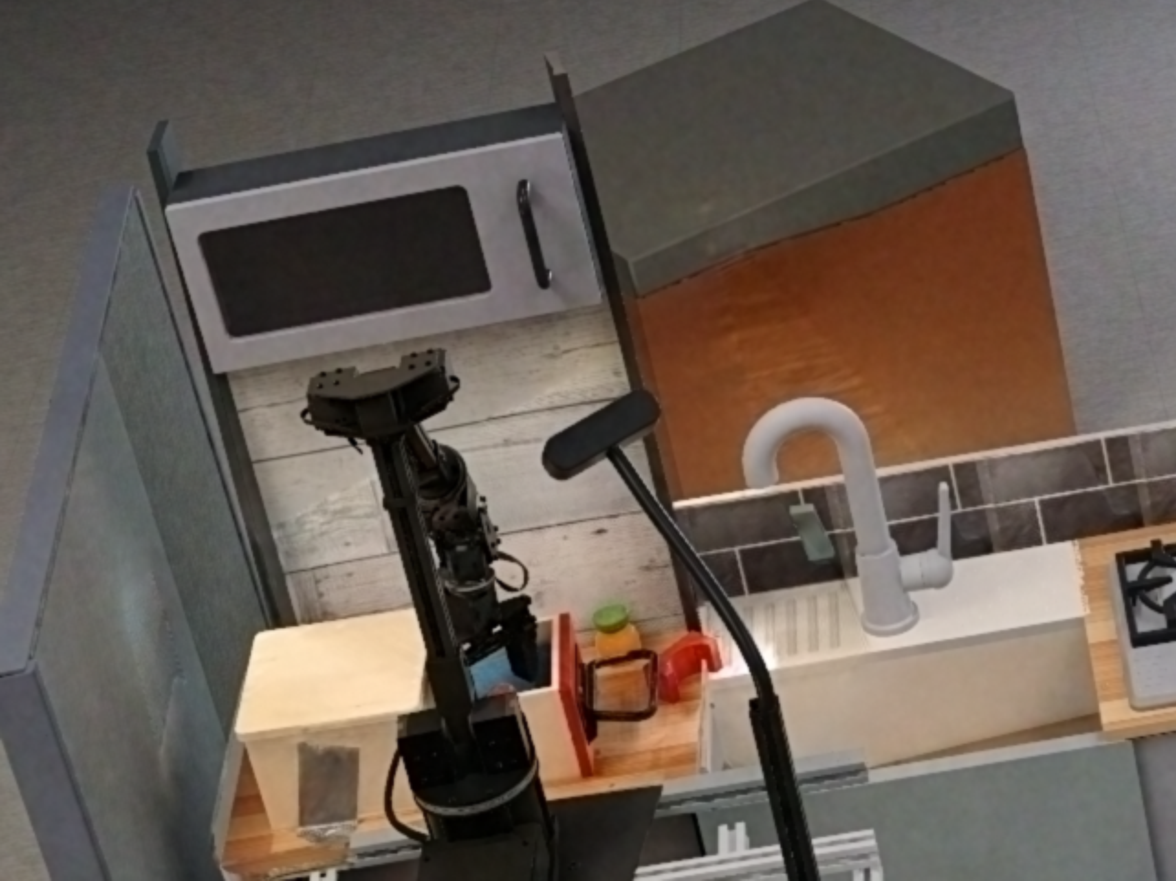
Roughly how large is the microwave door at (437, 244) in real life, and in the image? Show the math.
True size ≈ 31.9 cm
Edge pixels: (188, 291), (582, 217)
Size in pixels = √((582 - 188)² + (291 - 217)²) = 401 px
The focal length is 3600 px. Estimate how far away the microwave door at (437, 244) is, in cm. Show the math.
Distance from the camera = focal length · true size / size in pixels = 3600 · 31.9 / 401 = 286.4 cm
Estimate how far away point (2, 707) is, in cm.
264.0
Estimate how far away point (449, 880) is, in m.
2.586
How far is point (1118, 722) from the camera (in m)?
2.797
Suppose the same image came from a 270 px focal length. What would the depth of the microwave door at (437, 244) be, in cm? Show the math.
Distance from the camera = focal length · true size / size in pixels = 270 · 31.9 / 401 = 21.5 cm
